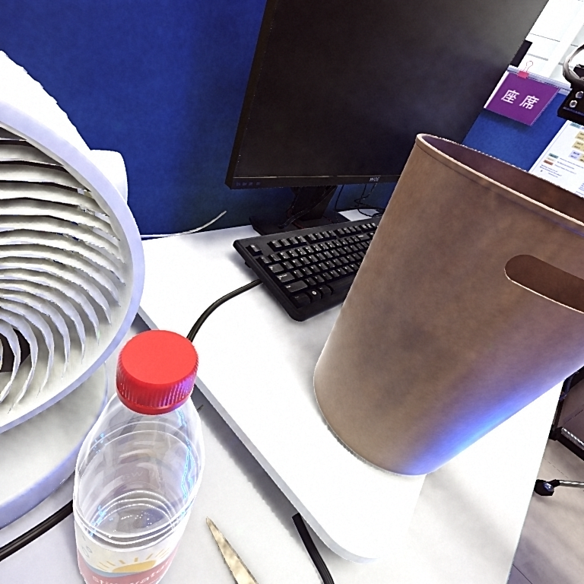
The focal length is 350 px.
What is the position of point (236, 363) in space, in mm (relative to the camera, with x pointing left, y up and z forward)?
(59, -75, 367)

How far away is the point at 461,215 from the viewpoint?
0.202 m

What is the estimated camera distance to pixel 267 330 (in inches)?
16.65

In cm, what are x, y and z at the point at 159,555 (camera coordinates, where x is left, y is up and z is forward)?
(7.4, -14.8, 19.4)

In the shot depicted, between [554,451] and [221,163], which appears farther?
[554,451]

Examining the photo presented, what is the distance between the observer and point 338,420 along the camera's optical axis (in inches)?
12.71

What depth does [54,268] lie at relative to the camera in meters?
0.174

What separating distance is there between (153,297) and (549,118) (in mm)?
959

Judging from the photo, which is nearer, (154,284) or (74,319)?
(74,319)

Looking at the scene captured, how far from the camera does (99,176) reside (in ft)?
0.500

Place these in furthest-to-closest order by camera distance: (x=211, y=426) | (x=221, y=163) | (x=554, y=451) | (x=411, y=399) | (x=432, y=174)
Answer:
1. (x=554, y=451)
2. (x=221, y=163)
3. (x=211, y=426)
4. (x=411, y=399)
5. (x=432, y=174)

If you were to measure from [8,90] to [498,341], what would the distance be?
27.1 centimetres

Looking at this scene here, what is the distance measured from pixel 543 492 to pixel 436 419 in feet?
5.083

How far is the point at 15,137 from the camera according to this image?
5.14 inches

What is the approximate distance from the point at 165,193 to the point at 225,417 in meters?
0.347

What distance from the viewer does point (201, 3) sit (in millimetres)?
394

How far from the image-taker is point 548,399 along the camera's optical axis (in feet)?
1.975

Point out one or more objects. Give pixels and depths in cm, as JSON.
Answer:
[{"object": "brown trash can", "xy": [438, 274], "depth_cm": 21.9}]
